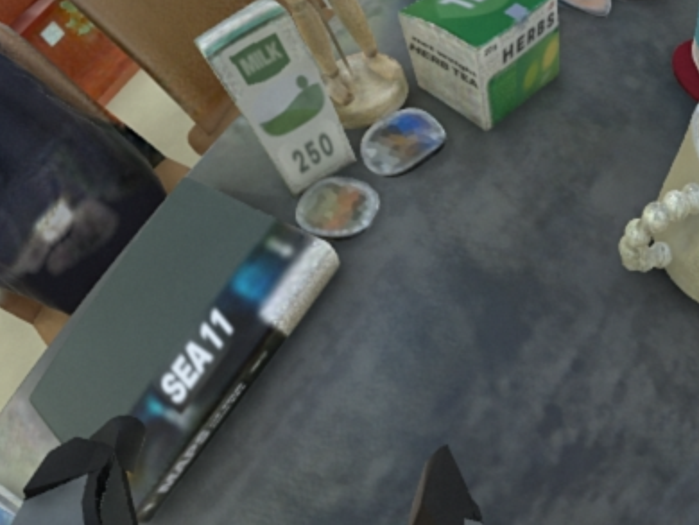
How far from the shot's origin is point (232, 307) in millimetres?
300

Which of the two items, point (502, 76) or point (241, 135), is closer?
point (502, 76)

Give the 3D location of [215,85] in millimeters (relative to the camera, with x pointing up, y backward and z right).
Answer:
(340, -889, -242)

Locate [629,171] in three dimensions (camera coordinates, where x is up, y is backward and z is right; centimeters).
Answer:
(6.1, -29.7, 18.8)

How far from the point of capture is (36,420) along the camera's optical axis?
1.096 feet

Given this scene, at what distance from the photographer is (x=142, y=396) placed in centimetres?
28.6

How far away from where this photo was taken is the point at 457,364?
273 mm

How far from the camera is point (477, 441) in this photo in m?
0.249

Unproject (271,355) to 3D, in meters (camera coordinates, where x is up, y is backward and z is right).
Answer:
(-0.057, -0.300, -0.047)

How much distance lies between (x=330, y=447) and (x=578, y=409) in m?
0.138

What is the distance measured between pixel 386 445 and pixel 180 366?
0.435 ft

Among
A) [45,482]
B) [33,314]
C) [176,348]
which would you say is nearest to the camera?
[45,482]

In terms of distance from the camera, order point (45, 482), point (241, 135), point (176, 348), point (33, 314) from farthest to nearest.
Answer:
point (33, 314), point (241, 135), point (176, 348), point (45, 482)

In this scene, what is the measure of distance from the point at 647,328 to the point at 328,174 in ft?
0.774

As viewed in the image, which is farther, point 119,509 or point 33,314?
point 33,314

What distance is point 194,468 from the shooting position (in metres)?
0.283

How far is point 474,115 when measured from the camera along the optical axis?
13.44 inches

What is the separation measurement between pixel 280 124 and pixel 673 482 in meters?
0.308

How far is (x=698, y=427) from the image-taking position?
21.6 cm

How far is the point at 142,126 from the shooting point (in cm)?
178.2

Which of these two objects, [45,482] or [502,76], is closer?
[45,482]

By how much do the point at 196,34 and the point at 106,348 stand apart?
2.375ft

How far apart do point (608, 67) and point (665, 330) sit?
209 mm
